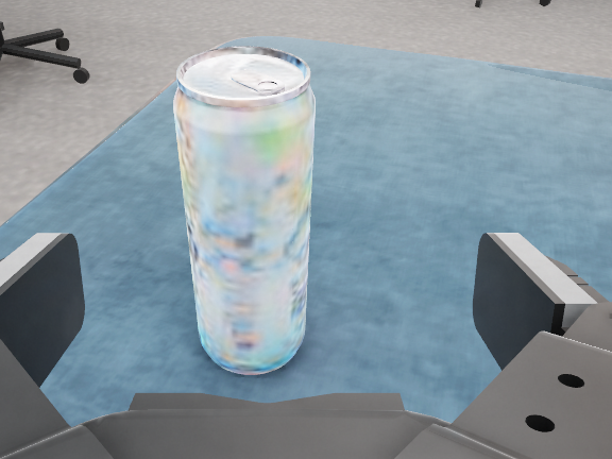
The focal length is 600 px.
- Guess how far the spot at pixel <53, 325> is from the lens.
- ~0.113 m
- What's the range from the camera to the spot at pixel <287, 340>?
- ~0.287 m
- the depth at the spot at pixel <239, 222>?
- ~0.234 m
